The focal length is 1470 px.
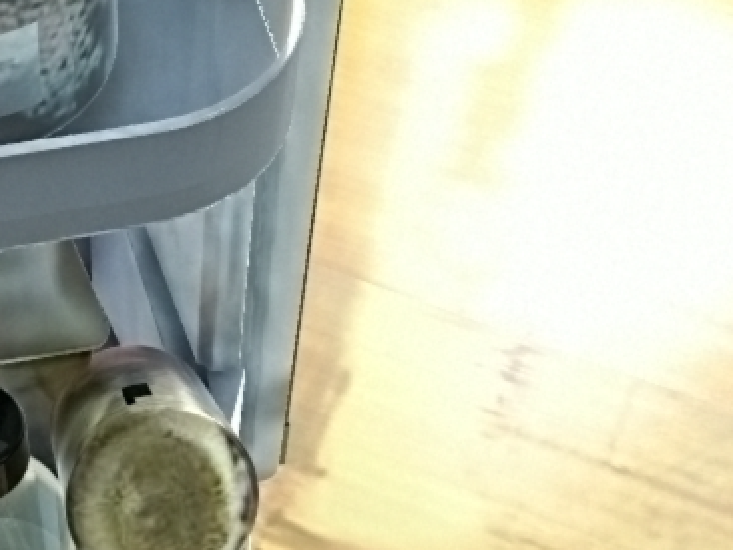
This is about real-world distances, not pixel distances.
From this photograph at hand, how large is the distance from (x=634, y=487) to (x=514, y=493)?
139mm

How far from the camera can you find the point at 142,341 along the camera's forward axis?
541mm

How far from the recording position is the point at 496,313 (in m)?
1.845

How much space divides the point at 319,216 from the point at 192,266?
1.447 m

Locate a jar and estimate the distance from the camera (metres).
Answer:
(132, 373), 0.455 metres

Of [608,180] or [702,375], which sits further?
[608,180]

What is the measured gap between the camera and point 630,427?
1756 mm

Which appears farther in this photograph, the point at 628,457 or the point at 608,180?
the point at 608,180

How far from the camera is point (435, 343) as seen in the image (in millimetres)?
1803

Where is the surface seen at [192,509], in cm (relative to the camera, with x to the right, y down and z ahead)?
(-5.0, 6.7, 42.0)

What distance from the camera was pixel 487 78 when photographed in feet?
6.982

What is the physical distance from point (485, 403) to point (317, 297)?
0.247m

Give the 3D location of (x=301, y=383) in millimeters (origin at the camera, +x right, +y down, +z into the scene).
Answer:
(-78, 129, 1740)

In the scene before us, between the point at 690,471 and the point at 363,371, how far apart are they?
15.46 inches

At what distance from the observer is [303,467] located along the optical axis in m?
1.665

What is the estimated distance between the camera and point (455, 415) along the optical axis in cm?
173.7

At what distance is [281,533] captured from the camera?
5.270 feet

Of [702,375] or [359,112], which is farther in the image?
[359,112]
